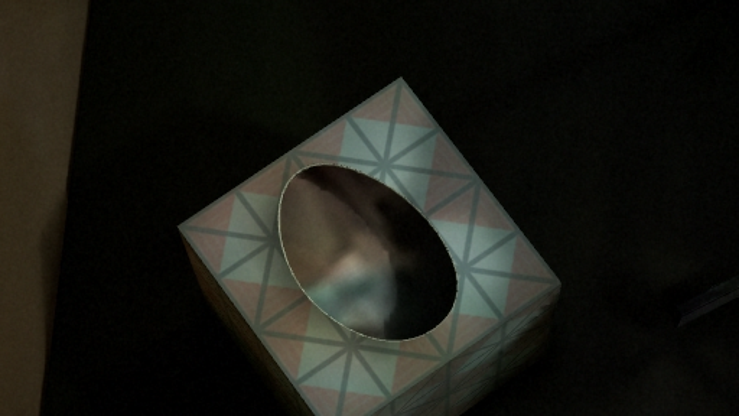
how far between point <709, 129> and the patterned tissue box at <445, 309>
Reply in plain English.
The 3D distance between point <709, 129> and the patterned tissue box at <445, 309> comes to 194 mm.
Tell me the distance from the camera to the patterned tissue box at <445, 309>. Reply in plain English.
The z-distance from the camera to the patterned tissue box at <445, 309> is 943 mm.
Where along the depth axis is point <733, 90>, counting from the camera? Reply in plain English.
In this image, the depth of point <733, 90> is roughly 1068 mm.
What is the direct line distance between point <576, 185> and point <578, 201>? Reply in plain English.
The distance of point <576, 185> from point <578, 201> is about 8 mm.
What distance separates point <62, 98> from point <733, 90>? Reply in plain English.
The 3D distance between point <62, 98> and point <733, 90> comes to 318 mm.
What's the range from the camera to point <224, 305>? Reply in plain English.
Point <224, 305> sits 958 mm from the camera.
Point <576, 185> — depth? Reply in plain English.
Point <576, 185> lies at roughly 1057 mm from the camera.
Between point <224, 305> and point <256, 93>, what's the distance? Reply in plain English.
The vector from point <224, 305> to point <256, 93> has a length of 151 mm.
